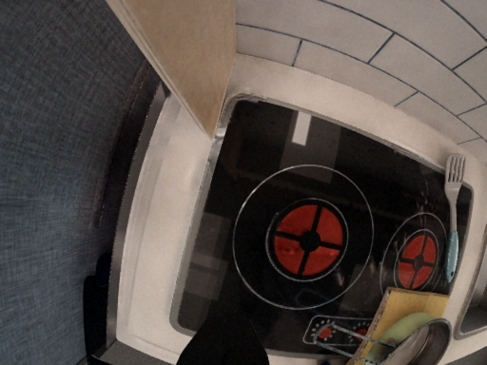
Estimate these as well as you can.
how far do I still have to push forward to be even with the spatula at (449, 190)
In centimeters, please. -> Approx. 5.6 centimeters.
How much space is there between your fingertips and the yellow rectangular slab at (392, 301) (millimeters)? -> About 141 millimeters from the yellow rectangular slab at (392, 301).
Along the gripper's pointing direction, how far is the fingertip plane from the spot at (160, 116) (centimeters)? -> Approx. 6.8 centimeters.
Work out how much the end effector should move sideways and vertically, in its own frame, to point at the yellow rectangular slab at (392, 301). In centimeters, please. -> The sideways and vertical offset from the gripper's axis to the yellow rectangular slab at (392, 301) is 13.0 centimeters right and 2.8 centimeters down.
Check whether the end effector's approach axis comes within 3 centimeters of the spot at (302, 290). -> no
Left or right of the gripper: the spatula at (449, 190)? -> Right.
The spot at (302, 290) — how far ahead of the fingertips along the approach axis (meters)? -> About 0.057 meters along the axis.
